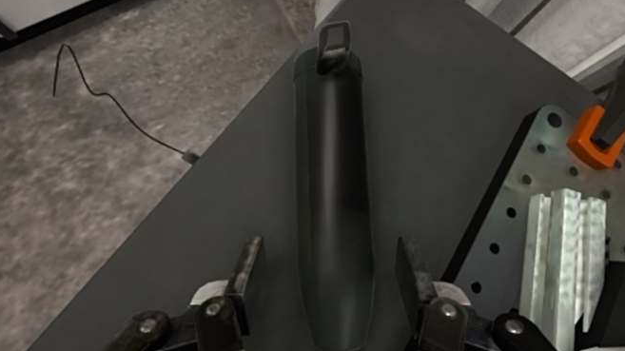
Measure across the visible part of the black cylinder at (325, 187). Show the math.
True size ~ 3.7 cm
Edges: (296, 188), (369, 186)
Size in the image = sqrt((369 - 296)**2 + (188 - 186)**2) = 73 px
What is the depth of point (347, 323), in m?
0.132
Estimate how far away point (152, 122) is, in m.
0.962
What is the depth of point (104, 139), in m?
0.929
